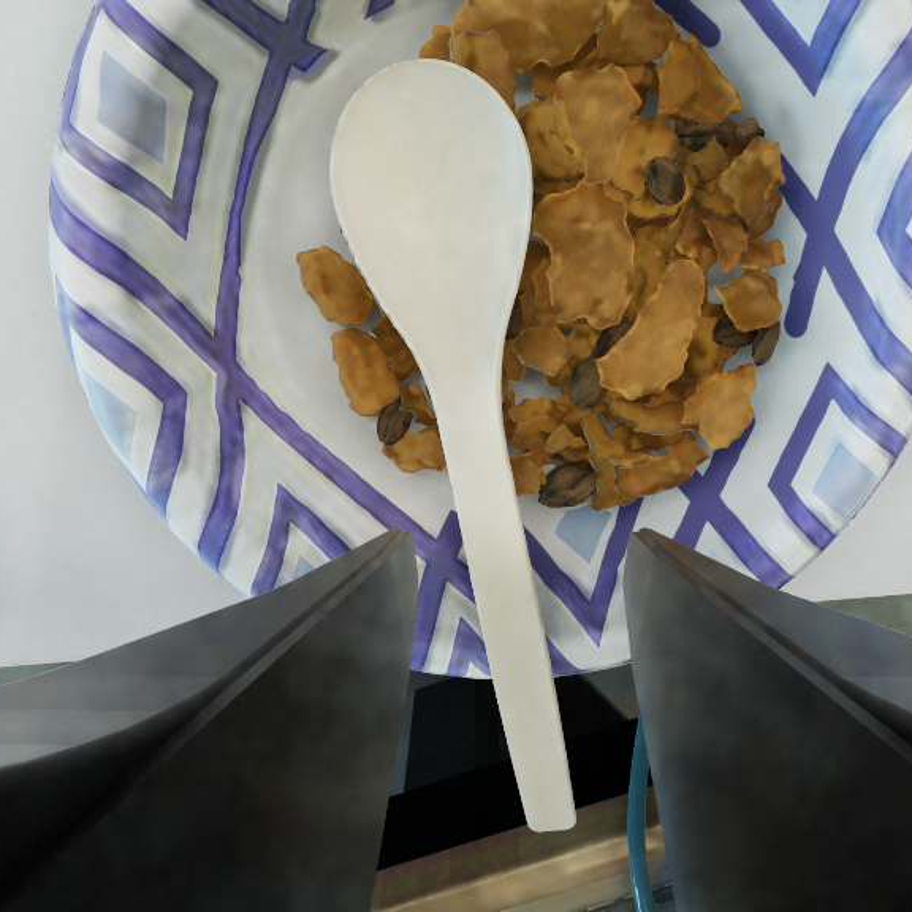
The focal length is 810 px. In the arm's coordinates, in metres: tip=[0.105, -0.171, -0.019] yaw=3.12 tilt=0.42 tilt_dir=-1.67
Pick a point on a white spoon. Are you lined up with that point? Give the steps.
White spoon: at (444, 148)
Where the gripper would land: (506, 404)
Gap right in the picture ≈ -0.012 m
Gap up in the picture ≈ 0.051 m
Picture right, in the arm's axes = (cos(yaw), sin(yaw)) = (cos(3.12), sin(3.12)) = (-1.000, 0.022)
Picture up, in the arm's axes = (-sin(yaw), cos(yaw)) = (-0.022, -1.000)
Move = gap right × picture right + gap up × picture up = -0.012 × (-1.000, 0.022) + 0.051 × (-0.022, -1.000) = (0.011, -0.051) m
Goal = tip + move = (0.105, -0.171) + (0.011, -0.051) = (0.116, -0.222) m
Distance to move = √(0.011² + (-0.051)²) = 0.052 m
Lined up (within 0.02 m)? 0.052 ≥ 0.02, so no
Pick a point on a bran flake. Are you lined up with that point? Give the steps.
Bran flake: at (596, 230)
Where the gripper would land: (506, 404)
Gap right in the picture ≈ 0.016 m
Gap up in the picture ≈ 0.036 m
Picture right, in the arm's axes = (cos(yaw), sin(yaw)) = (cos(3.12), sin(3.12)) = (-1.000, 0.022)
Picture up, in the arm's axes = (-sin(yaw), cos(yaw)) = (-0.022, -1.000)
Move = gap right × picture right + gap up × picture up = 0.016 × (-1.000, 0.022) + 0.036 × (-0.022, -1.000) = (-0.017, -0.036) m
Goal = tip + move = (0.105, -0.171) + (-0.017, -0.036) = (0.088, -0.207) m
Distance to move = √((-0.017)² + (-0.036)²) = 0.040 m
Lined up (within 0.02 m)? 0.040 ≥ 0.02, so no
